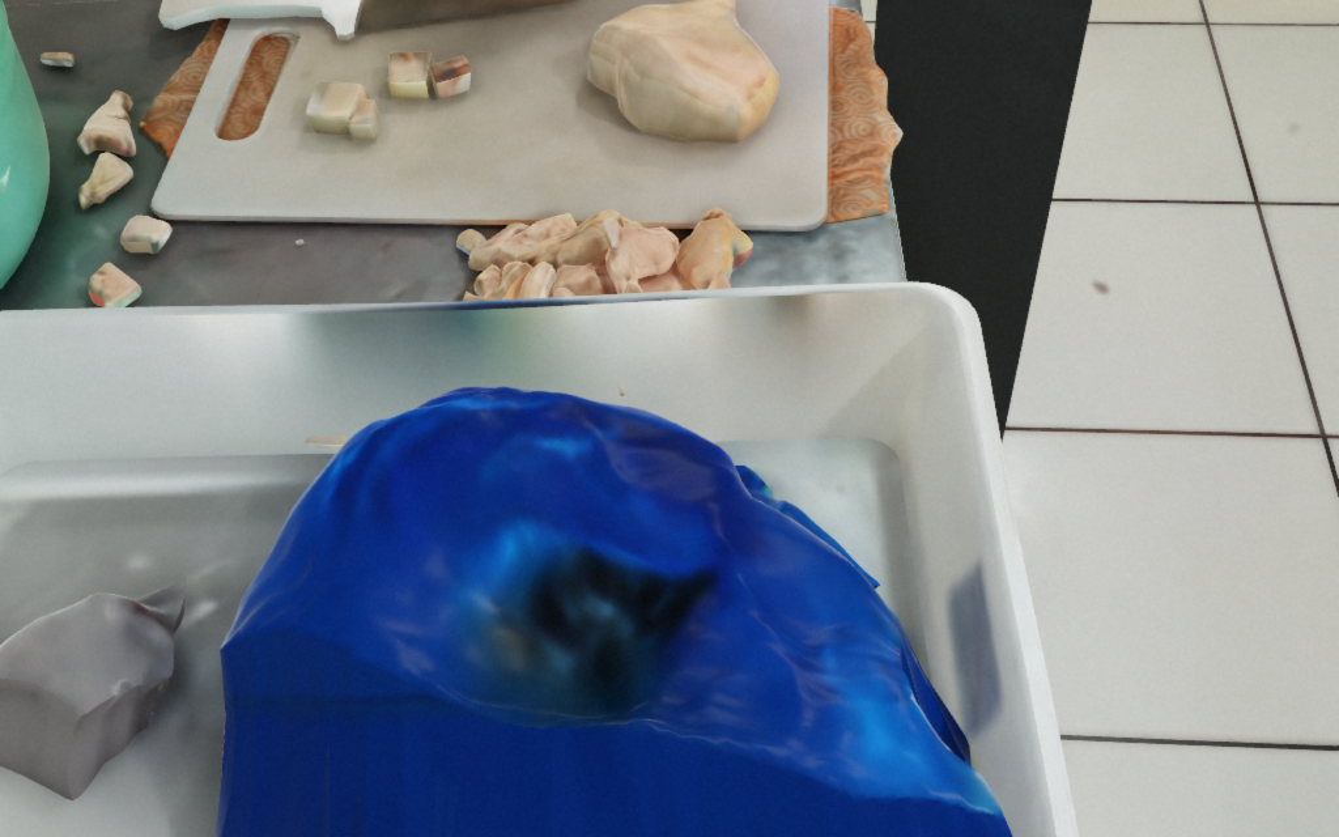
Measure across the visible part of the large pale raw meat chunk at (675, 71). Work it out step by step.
Actual size ≈ 10.8 cm
Edges: (588, 71), (776, 71)
Size in pixels = 776 − 588 = 188 px
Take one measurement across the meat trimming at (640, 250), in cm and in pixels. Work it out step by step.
Actual size ≈ 2.6 cm
Edges: (628, 227), (652, 274)
Size in pixels = √((652 − 628)² + (274 − 227)²) = 53 px
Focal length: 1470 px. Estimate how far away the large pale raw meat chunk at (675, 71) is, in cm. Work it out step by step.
Depth = focal length × actual size ÷ size in pixels = 1470 × 10.8 ÷ 188 = 84.4 cm
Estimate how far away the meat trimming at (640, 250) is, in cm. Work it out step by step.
Depth = focal length × actual size ÷ size in pixels = 1470 × 2.6 ÷ 53 = 72.1 cm
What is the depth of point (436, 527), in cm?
53.5
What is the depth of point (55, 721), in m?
0.579
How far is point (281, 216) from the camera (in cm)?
79.1
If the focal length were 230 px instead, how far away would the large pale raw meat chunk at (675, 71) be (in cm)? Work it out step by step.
Depth = focal length × actual size ÷ size in pixels = 230 × 10.8 ÷ 188 = 13.2 cm
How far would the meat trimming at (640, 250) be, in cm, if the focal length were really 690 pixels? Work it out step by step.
Depth = focal length × actual size ÷ size in pixels = 690 × 2.6 ÷ 53 = 33.8 cm
